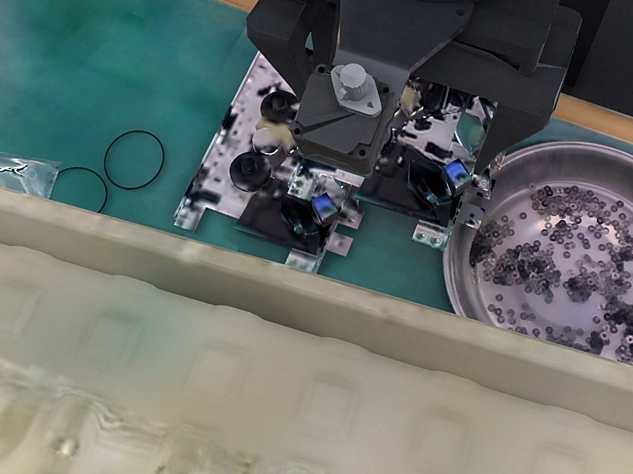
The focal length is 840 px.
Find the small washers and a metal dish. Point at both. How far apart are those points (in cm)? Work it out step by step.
Small washers: pixel (617, 302), depth: about 41.8 cm
Metal dish: pixel (596, 165), depth: about 43.8 cm
Offset in the image plane: about 6.9 cm
Depth offset = 43.8 - 41.8 = 2.0 cm
Distance = sqrt(offset in the image plane^2 + depth offset^2) = sqrt(6.9^2 + 2.0^2) = 7.2 cm
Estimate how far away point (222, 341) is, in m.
0.244
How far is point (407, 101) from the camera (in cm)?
40.8
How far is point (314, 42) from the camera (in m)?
0.383
